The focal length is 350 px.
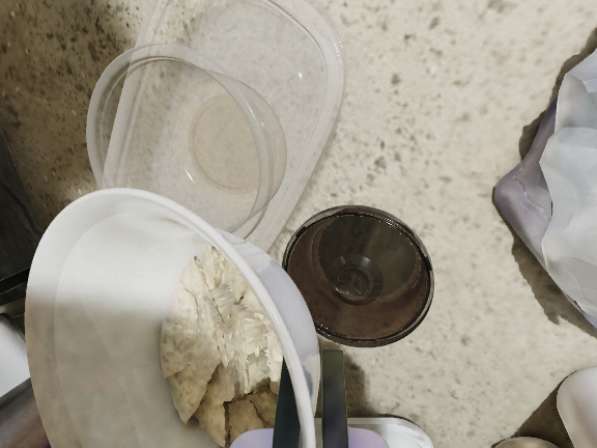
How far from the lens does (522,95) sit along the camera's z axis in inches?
8.75

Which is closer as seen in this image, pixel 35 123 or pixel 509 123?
pixel 509 123

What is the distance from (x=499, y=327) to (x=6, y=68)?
1.690 ft

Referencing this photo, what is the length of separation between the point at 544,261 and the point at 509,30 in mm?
156

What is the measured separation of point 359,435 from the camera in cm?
9.5

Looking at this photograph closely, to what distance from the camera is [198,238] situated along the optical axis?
166 mm

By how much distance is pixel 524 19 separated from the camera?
21.0 cm

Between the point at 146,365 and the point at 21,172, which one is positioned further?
the point at 21,172

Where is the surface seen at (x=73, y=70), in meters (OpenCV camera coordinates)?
(-0.206, -0.141, 0.335)

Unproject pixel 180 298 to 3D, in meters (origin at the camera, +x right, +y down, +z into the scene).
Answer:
(-0.062, 0.040, 0.190)

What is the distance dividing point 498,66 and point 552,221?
10.8 centimetres

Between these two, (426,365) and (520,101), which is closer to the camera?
(520,101)

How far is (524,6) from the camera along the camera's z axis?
0.208 metres

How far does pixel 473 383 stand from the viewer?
0.299 meters

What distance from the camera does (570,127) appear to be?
17.7cm

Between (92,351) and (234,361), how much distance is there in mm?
73

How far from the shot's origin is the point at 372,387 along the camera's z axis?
1.102 ft
